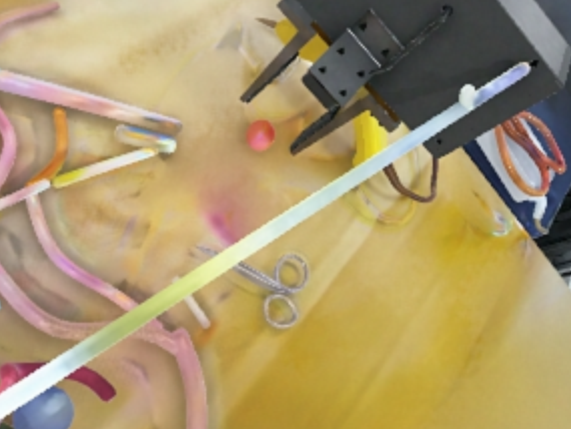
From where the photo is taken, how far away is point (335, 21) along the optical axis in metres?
0.32

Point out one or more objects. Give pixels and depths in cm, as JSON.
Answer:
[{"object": "long pink curved tube", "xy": [3, 279], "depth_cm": 32.1}, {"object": "small steel scissors", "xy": [243, 269], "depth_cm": 40.6}, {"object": "red handled scissors", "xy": [527, 145], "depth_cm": 57.0}]

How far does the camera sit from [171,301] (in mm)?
190

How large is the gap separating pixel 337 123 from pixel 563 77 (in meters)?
0.13

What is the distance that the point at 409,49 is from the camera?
0.990 feet

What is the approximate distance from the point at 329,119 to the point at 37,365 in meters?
0.22

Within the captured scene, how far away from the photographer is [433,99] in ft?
1.06

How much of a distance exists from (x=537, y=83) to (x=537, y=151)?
1.019 feet

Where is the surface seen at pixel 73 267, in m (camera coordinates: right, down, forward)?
(-0.121, 0.031, 0.344)

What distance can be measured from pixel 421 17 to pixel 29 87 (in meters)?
0.23

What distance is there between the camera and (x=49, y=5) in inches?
15.17

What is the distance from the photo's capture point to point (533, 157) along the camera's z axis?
57.3 centimetres

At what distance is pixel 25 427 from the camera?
0.22 meters

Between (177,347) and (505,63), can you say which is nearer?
(505,63)

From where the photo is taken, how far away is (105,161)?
37.4cm

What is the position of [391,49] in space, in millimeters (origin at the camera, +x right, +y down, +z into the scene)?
(57, -88, 314)
